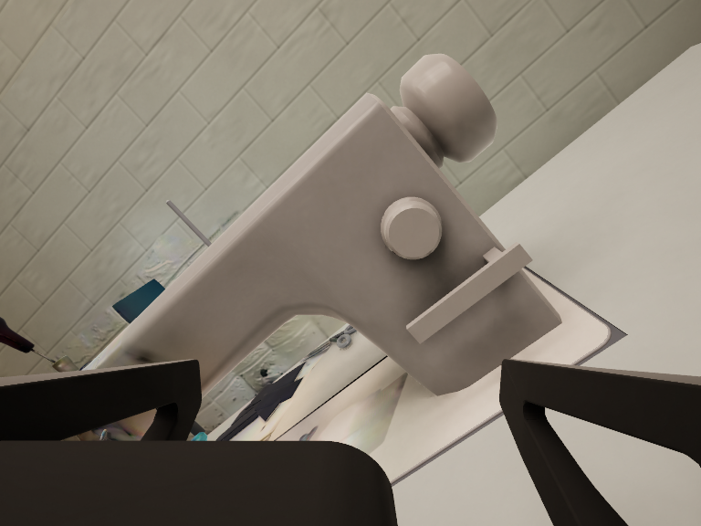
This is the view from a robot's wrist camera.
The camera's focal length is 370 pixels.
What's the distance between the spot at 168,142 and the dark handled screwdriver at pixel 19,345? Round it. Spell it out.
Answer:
forty centimetres
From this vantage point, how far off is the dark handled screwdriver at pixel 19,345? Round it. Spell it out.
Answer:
thirty-six centimetres
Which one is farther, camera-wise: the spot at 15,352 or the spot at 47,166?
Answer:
the spot at 15,352
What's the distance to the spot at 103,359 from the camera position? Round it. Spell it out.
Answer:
thirty-two centimetres
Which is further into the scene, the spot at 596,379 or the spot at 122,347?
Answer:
the spot at 122,347
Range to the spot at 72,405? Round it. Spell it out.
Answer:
six centimetres
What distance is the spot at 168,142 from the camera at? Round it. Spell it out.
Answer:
sixty-four centimetres
